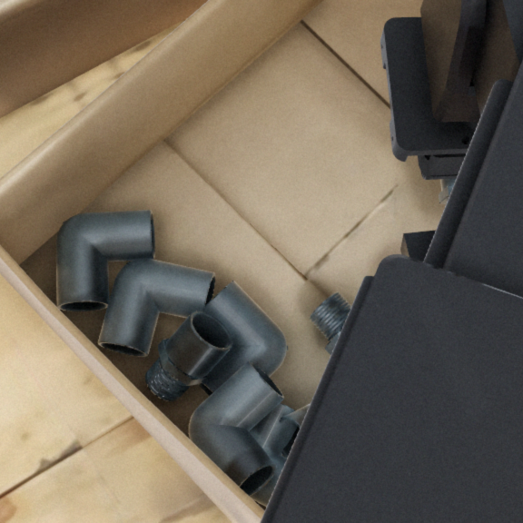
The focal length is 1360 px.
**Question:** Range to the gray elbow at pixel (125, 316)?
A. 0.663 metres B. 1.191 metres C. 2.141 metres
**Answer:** A

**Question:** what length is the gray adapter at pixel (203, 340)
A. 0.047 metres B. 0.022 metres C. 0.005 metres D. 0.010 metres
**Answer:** A

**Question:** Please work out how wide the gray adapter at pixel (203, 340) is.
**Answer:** 0.026 metres

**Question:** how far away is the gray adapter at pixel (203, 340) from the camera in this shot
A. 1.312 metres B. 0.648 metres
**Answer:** B

